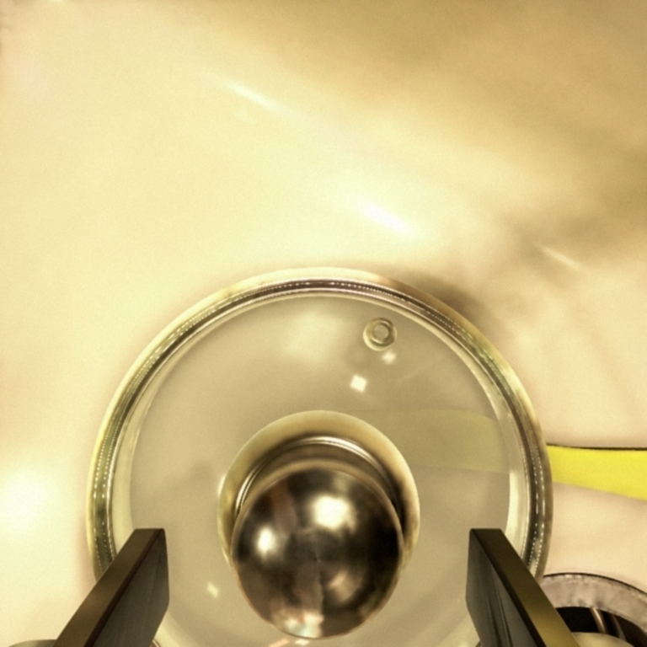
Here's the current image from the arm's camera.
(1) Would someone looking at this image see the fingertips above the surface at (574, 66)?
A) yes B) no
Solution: B) no
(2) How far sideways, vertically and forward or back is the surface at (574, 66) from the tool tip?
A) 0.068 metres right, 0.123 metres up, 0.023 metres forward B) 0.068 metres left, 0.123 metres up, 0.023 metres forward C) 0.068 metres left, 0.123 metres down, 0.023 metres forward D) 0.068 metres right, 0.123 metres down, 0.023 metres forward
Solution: A) 0.068 metres right, 0.123 metres up, 0.023 metres forward
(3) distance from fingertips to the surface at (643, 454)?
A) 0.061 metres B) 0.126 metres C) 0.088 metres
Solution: B) 0.126 metres
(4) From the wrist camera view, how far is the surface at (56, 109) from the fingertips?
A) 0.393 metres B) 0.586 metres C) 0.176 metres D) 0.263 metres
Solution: C) 0.176 metres
